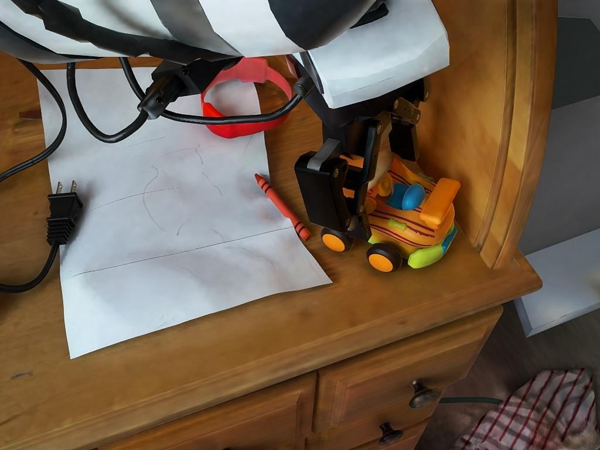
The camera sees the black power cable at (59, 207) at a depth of 0.506 metres.
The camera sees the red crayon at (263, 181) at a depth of 0.538 metres.
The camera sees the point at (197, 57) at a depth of 0.228 metres.
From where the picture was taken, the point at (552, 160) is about 1.260 metres away.
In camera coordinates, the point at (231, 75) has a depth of 0.602 metres.
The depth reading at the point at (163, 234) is 0.505 metres.
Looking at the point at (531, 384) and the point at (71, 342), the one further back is the point at (531, 384).
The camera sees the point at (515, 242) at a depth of 0.480 metres.
